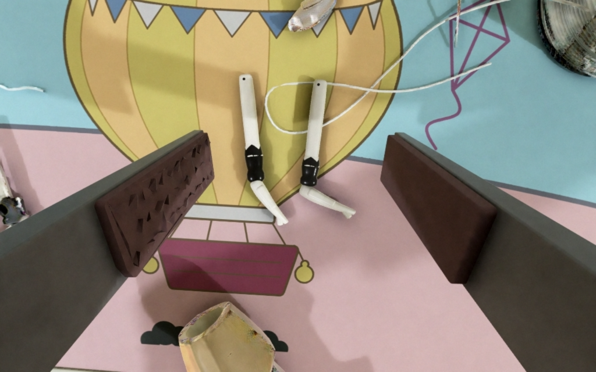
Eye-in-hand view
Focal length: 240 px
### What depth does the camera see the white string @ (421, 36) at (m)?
Roughly 0.141 meters.

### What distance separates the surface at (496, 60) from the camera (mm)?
Maybe 144 millimeters.

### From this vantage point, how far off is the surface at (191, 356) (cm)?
I'd say 12.2 centimeters.

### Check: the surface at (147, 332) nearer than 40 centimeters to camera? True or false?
True.

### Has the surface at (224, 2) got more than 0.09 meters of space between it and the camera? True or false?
True.

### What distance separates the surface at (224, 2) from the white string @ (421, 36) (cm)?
Around 11.8 centimeters.

